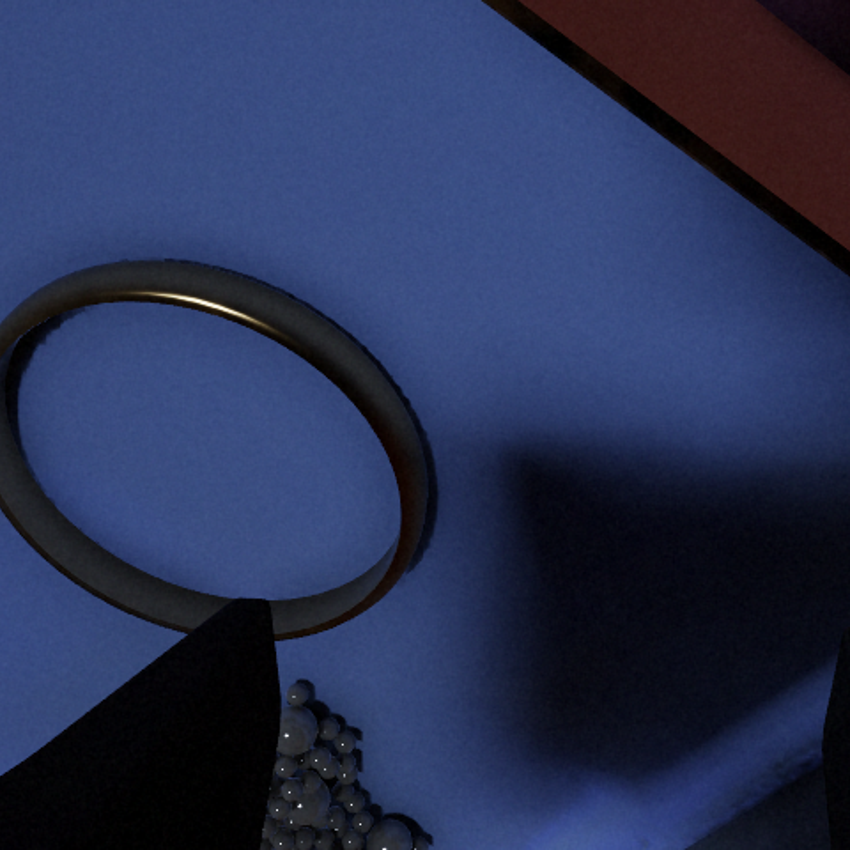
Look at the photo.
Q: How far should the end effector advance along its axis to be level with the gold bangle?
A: Around 6.1 cm to go.
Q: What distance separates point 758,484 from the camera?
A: That's 17.4 cm.
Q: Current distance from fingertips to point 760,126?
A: It measures 5.1 cm.
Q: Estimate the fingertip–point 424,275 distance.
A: About 6.5 cm straight-line.
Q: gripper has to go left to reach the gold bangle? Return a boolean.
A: True
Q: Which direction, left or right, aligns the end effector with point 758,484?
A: Right, as far as I can tell.
